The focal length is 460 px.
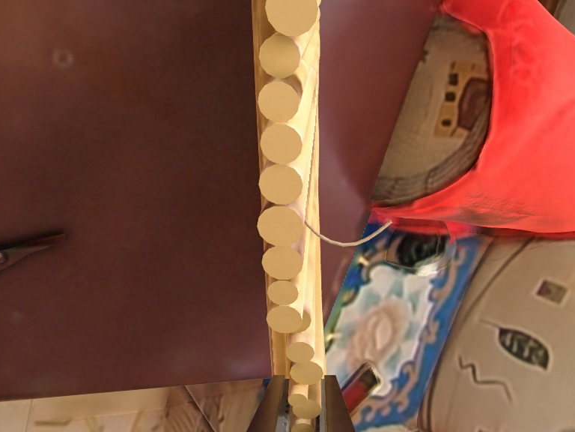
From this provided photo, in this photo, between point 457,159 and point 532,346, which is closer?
point 457,159

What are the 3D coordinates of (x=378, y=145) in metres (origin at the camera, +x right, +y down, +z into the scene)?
(0.124, -0.095, 0.623)

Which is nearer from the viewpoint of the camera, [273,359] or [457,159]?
[273,359]

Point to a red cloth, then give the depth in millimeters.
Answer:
(569,163), 629 millimeters

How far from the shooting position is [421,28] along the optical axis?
59.0 cm

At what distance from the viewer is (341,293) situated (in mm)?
742

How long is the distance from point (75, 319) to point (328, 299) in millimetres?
340

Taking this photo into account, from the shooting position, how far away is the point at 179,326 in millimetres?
552

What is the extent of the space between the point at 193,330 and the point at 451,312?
0.633m

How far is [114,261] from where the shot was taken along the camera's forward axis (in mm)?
479

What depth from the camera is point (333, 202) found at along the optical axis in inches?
24.22

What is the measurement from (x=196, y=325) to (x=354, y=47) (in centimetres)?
38.2

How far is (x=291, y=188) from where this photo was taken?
10.3cm

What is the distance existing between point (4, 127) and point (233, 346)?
0.366 meters

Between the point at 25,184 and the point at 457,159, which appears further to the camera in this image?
the point at 457,159

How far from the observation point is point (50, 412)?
997 mm

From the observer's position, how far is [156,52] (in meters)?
0.428

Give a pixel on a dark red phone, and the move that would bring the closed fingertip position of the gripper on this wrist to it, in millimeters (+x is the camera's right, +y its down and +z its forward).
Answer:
(354, 382), offset (116, 230, 658)

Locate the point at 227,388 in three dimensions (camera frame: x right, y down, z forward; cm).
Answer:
(-11.4, 33.4, 90.4)
